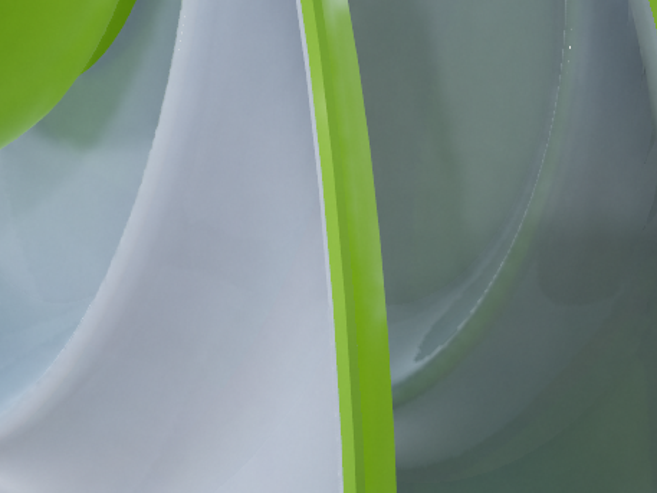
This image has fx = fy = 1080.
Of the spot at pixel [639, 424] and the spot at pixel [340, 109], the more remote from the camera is the spot at pixel [639, 424].
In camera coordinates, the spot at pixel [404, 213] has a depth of 233mm.
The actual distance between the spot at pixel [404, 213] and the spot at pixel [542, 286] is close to 55mm.
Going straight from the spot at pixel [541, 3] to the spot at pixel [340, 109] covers 116mm.
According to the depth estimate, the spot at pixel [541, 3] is 205mm from the camera.
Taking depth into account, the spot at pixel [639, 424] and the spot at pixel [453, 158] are 66mm apart.
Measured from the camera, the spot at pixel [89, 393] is 142mm away.
